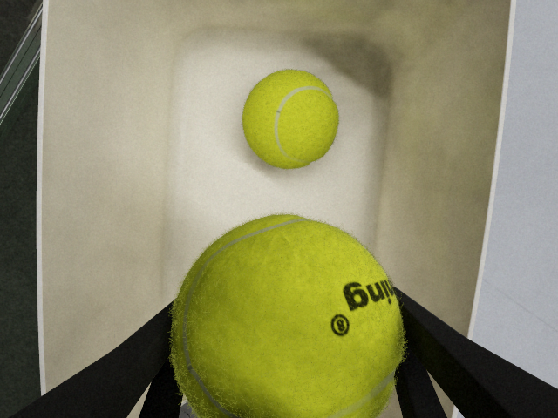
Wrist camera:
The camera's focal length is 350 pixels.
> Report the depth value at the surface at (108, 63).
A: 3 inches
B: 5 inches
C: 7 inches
C: 7 inches
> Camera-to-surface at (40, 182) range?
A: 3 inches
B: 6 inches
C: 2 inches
B: 6 inches
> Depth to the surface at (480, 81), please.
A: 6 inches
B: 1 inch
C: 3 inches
A: 6 inches
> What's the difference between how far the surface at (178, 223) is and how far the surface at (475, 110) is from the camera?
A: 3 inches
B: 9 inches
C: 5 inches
C: 5 inches
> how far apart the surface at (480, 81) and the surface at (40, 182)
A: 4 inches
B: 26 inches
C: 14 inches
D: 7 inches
D: 7 inches
